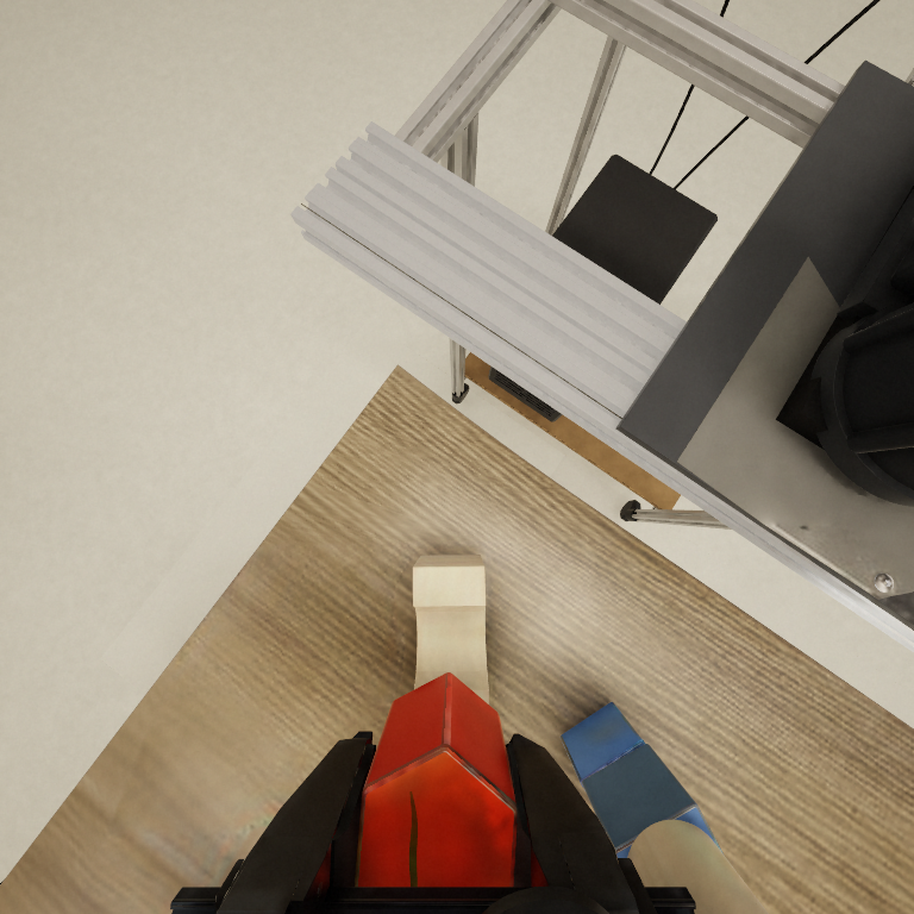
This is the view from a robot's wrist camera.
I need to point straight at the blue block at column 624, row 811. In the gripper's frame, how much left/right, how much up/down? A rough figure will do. Right: 0.06 m, down: 0.02 m.
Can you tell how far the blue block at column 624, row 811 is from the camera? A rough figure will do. Approximately 0.12 m.
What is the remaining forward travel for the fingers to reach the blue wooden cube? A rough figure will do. Approximately 0.05 m.
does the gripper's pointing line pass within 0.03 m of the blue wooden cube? No.
